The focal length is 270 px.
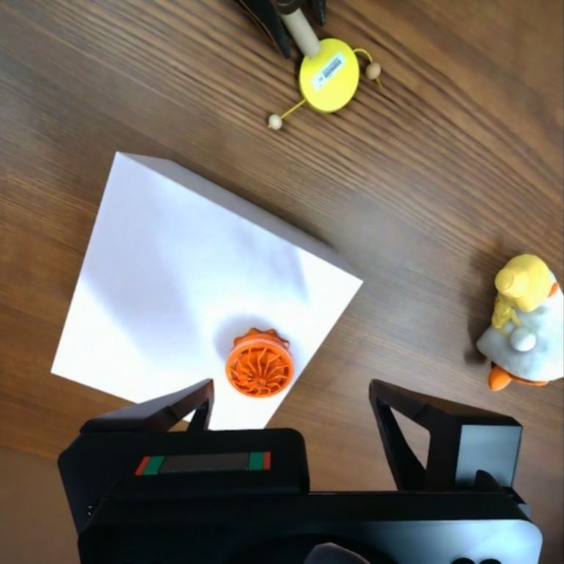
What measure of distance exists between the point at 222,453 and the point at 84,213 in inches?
11.52

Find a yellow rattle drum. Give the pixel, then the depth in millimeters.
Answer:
(323, 78), 229 millimeters

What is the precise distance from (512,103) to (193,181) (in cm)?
29.5

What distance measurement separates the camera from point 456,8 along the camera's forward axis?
22.3 centimetres

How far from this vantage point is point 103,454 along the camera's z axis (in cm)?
7.7

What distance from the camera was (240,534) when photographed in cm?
6.0

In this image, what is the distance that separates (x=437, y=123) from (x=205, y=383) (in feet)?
0.96

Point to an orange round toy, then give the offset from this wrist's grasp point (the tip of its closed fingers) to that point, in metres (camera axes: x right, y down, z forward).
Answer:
[248,367], offset (-0.031, -0.001, 0.039)

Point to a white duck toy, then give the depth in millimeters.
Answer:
[525,341], 264 millimeters

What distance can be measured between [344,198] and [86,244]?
0.27 m

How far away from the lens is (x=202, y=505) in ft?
0.20

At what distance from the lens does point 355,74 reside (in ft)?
0.75

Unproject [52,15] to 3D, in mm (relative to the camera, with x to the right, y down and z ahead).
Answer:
(-184, -213, 218)

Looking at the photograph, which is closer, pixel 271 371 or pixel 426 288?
pixel 271 371

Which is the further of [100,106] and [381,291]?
[381,291]

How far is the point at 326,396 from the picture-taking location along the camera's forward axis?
1.198 feet

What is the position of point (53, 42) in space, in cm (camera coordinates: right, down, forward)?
(-18.8, -19.7, 22.3)

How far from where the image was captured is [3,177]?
10.18 inches

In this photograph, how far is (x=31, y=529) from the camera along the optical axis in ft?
1.07

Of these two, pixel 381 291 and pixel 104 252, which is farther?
pixel 381 291
